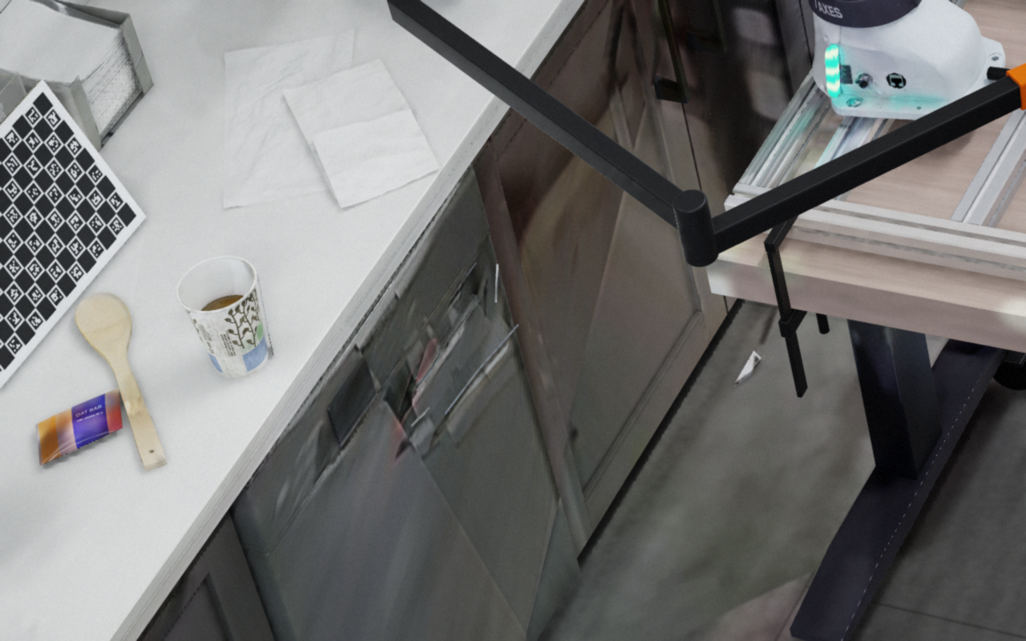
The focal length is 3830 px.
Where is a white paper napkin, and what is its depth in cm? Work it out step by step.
Pixel: (345, 162)
Opposite edges: (326, 173), (422, 133)
Size in the image = sqrt((422 - 326)^2 + (173 - 133)^2) = 104 px
Actual size: about 12.2 cm
Distance = focal length * actual size / size in the image = 3830 * 12.2 / 104 = 449.3 cm
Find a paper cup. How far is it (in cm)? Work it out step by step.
Pixel: (233, 339)
Opposite edges: (202, 261), (262, 366)
Size in the image = sqrt((262 - 202)^2 + (366 - 261)^2) = 121 px
Actual size: about 13.3 cm
Distance = focal length * actual size / size in the image = 3830 * 13.3 / 121 = 421.0 cm
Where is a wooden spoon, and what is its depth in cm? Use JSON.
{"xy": [103, 315], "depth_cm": 427.6}
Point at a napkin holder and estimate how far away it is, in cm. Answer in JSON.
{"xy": [73, 98], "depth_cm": 443.4}
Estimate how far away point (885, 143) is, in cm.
353.0
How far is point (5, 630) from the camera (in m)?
3.951
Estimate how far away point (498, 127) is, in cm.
450.5
